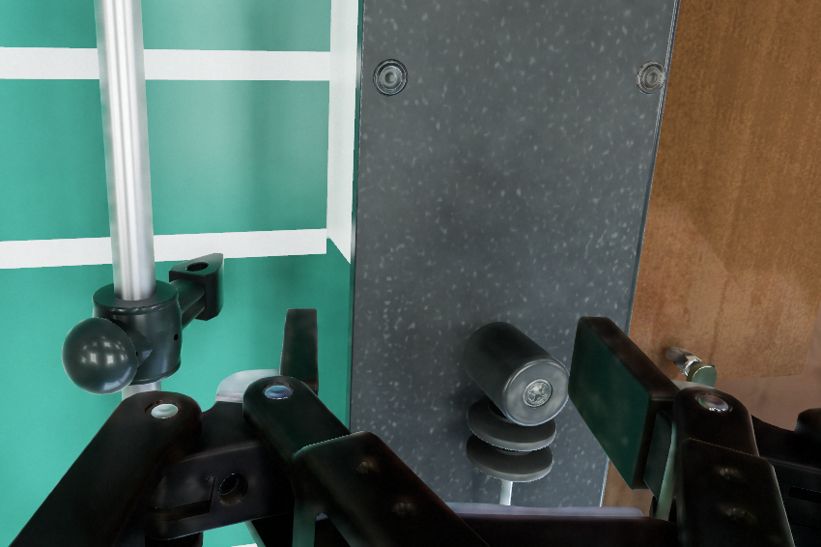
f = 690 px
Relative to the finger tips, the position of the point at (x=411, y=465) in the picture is lower.
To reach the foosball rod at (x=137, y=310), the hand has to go left.
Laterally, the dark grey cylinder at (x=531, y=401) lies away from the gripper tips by 1.7 in right.
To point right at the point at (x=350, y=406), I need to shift 0.7 in left and 2.5 in down.
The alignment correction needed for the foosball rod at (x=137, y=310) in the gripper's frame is 3.8 in left and 1.1 in down.
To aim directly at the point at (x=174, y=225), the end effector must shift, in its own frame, down.
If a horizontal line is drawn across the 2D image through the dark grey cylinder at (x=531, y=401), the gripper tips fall above it.
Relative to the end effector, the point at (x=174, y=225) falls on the left.
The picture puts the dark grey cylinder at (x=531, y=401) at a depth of 9.4 in.
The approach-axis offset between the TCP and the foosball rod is 3.3 in.
